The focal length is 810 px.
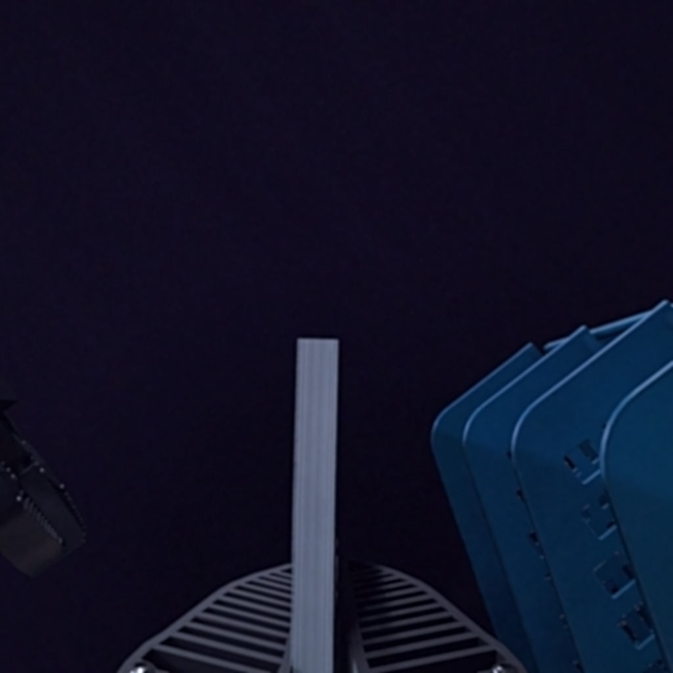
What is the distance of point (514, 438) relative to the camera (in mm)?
285

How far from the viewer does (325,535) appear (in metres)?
0.11

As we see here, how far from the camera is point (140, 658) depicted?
0.11 m

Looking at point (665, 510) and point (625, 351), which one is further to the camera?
point (625, 351)

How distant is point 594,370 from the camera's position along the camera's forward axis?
0.948 feet

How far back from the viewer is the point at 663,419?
0.20m

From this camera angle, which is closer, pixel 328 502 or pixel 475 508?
pixel 328 502

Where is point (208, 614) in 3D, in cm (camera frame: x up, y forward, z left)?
(-4.4, 12.7, 2.0)

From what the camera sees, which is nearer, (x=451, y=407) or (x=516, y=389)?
(x=516, y=389)

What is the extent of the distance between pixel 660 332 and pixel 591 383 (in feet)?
0.10

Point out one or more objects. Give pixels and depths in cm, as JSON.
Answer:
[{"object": "magazine", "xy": [321, 362], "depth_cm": 11.5}]

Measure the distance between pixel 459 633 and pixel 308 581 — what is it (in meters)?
0.03

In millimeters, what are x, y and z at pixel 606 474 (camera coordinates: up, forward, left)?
(-34, 202, -67)

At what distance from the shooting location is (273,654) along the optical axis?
11.8 centimetres

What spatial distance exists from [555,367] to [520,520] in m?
0.07

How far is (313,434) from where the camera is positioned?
115 mm

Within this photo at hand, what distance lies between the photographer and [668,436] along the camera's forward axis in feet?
0.67

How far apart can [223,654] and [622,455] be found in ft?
0.41
